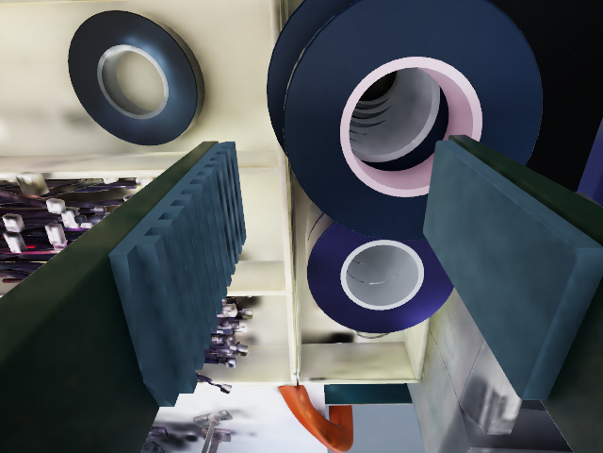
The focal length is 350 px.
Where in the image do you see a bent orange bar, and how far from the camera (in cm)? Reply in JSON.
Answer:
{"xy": [310, 418], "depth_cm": 35.2}

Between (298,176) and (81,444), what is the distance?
0.313ft

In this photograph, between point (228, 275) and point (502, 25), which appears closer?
point (228, 275)

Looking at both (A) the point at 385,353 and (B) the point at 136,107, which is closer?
(B) the point at 136,107

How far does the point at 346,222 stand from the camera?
0.409 feet

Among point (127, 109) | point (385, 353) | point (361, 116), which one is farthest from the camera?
point (385, 353)

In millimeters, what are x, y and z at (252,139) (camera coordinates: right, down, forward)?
(-36, -63, 252)

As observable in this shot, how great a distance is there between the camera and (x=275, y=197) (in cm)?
27.2

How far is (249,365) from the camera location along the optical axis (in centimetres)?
32.3

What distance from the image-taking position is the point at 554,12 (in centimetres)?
21.7

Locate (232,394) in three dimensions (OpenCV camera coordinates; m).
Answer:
(-0.075, 0.181, 0.376)

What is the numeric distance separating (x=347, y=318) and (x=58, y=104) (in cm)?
24.4

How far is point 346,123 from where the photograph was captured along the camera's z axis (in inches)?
4.28

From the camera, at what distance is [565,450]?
0.213 m

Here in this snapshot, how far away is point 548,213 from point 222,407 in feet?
1.361

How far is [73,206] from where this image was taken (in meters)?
0.251

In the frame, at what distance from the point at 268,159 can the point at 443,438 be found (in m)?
0.239

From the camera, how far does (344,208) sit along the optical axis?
0.122 m
